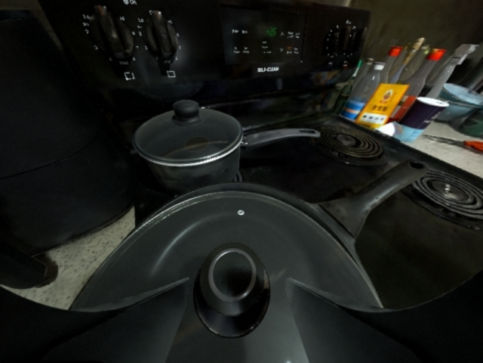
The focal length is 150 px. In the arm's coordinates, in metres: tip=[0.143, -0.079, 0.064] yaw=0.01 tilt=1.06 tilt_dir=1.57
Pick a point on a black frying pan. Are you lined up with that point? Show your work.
Black frying pan: pixel (342, 213)
Going straight down, the gripper lands at: (238, 284)
Offset right in the image ≈ 0.137 m
Offset up in the image ≈ 0.082 m
Image right, in the arm's axes = (cos(yaw), sin(yaw)) = (cos(0.01), sin(0.01)) = (1.000, 0.010)
Image up, in the arm's axes = (-sin(yaw), cos(yaw)) = (-0.010, 1.000)
Move = offset right * image right + offset up * image up = 0.137 * (1.000, 0.010) + 0.082 * (-0.010, 1.000) = (0.136, 0.083) m
Goal = tip + move = (0.143, -0.079) + (0.136, 0.083) = (0.279, 0.004) m
Length of the move = sqrt(0.136^2 + 0.083^2) = 0.159 m
Lined up (within 0.02 m)? 0.159 >= 0.02, so no
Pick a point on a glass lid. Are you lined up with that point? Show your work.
Glass lid: pixel (198, 128)
Going straight down, the gripper lands at: (238, 284)
Offset right in the image ≈ -0.070 m
Offset up in the image ≈ 0.207 m
Image right, in the arm's axes = (cos(yaw), sin(yaw)) = (cos(0.01), sin(0.01)) = (1.000, 0.010)
Image up, in the arm's axes = (-sin(yaw), cos(yaw)) = (-0.010, 1.000)
Move = offset right * image right + offset up * image up = -0.070 * (1.000, 0.010) + 0.207 * (-0.010, 1.000) = (-0.072, 0.206) m
Goal = tip + move = (0.143, -0.079) + (-0.072, 0.206) = (0.071, 0.127) m
Length of the move = sqrt((-0.072)^2 + 0.206^2) = 0.218 m
Lined up (within 0.02 m)? 0.218 >= 0.02, so no
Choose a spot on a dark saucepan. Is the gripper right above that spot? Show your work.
Dark saucepan: pixel (183, 173)
Going straight down, the gripper lands at: (238, 284)
Offset right in the image ≈ -0.090 m
Offset up in the image ≈ 0.146 m
Image right, in the arm's axes = (cos(yaw), sin(yaw)) = (cos(0.01), sin(0.01)) = (1.000, 0.010)
Image up, in the arm's axes = (-sin(yaw), cos(yaw)) = (-0.010, 1.000)
Move = offset right * image right + offset up * image up = -0.090 * (1.000, 0.010) + 0.146 * (-0.010, 1.000) = (-0.091, 0.145) m
Goal = tip + move = (0.143, -0.079) + (-0.091, 0.145) = (0.052, 0.066) m
Length of the move = sqrt((-0.091)^2 + 0.145^2) = 0.171 m
Lined up (within 0.02 m)? 0.171 >= 0.02, so no
